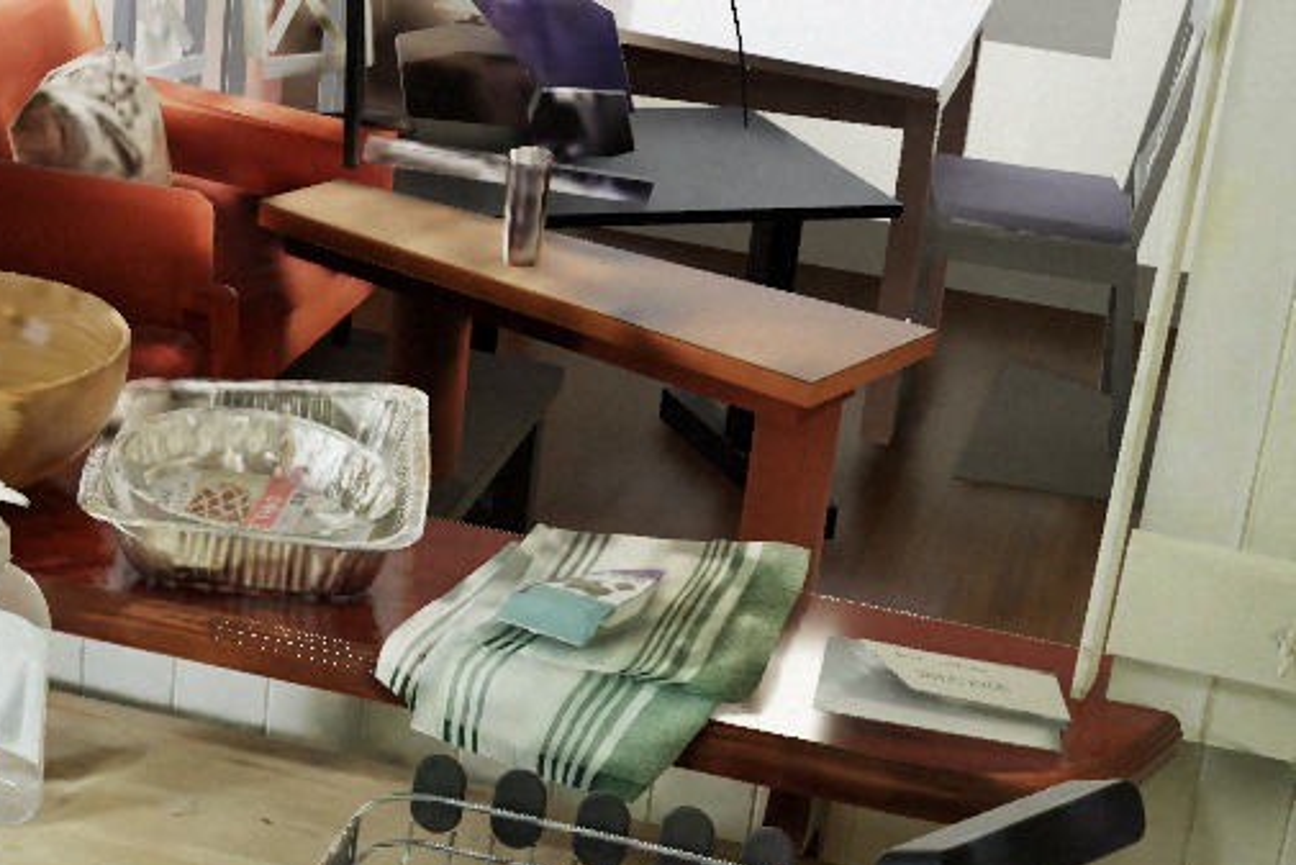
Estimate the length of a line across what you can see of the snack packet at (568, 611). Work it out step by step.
Real size ≈ 10.7 cm
Endpoints: (505, 621), (646, 600)
Size in pixels = √((646 − 505)² + (621 − 600)²) = 143 px
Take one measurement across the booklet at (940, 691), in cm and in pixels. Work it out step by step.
Real size ≈ 18.9 cm
Endpoints: (819, 671), (1070, 714)
Size in pixels = √((1070 − 819)² + (714 − 671)²) = 255 px
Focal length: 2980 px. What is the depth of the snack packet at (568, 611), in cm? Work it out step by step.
Depth = focal length × real size ÷ size in pixels = 2980 × 10.7 ÷ 143 = 223.0 cm
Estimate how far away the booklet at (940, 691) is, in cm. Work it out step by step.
Depth = focal length × real size ÷ size in pixels = 2980 × 18.9 ÷ 255 = 220.9 cm
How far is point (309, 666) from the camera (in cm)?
223.8
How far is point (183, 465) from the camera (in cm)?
244.8
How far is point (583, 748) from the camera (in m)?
2.16
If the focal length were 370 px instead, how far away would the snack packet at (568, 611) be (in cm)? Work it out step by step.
Depth = focal length × real size ÷ size in pixels = 370 × 10.7 ÷ 143 = 27.7 cm
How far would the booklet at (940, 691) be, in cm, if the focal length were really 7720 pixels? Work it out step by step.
Depth = focal length × real size ÷ size in pixels = 7720 × 18.9 ÷ 255 = 572.2 cm
